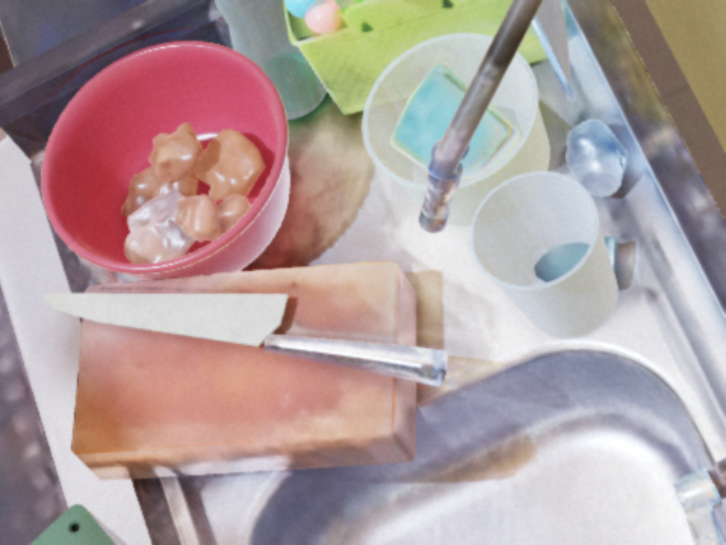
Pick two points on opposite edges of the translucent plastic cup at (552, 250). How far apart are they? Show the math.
Physical size ≈ 8.8 cm
Endpoints: (507, 296), (596, 207)
Apparent size = √((596 - 507)² + (296 - 207)²) = 126 px
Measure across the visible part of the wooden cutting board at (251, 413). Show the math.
Physical size ≈ 25.2 cm
Endpoints: (75, 398), (415, 428)
Apparent size = √((415 - 75)² + (428 - 398)²) = 341 px
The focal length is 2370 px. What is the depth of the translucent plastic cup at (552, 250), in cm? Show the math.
Distance = focal length · physical size / apparent size = 2370 · 8.8 / 126 = 165.5 cm
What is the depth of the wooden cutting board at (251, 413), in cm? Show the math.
Distance = focal length · physical size / apparent size = 2370 · 25.2 / 341 = 175.1 cm
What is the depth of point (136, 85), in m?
1.853
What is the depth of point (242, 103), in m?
1.847
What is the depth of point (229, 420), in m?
1.700
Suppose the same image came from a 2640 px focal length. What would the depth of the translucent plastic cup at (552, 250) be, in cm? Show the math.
Distance = focal length · physical size / apparent size = 2640 · 8.8 / 126 = 184.4 cm
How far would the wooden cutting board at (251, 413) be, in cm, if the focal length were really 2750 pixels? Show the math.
Distance = focal length · physical size / apparent size = 2750 · 25.2 / 341 = 203.2 cm
